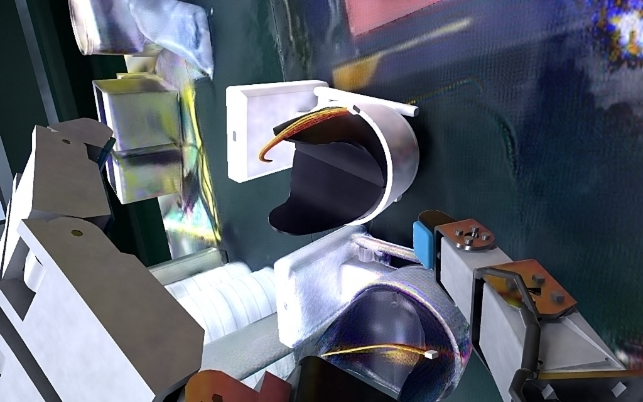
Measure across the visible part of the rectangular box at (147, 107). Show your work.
Real size ≈ 18.0 cm
Edges: (98, 114), (177, 103)
Size in pixels = √((177 - 98)² + (114 - 103)²) = 80 px
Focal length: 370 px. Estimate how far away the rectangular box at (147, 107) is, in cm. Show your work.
Depth = focal length · real size / size in pixels = 370 · 18.0 / 80 = 83.2 cm
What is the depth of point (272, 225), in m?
0.305
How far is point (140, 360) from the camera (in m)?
0.084
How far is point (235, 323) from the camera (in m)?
0.600
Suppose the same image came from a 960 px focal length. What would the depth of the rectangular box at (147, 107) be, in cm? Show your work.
Depth = focal length · real size / size in pixels = 960 · 18.0 / 80 = 216.0 cm
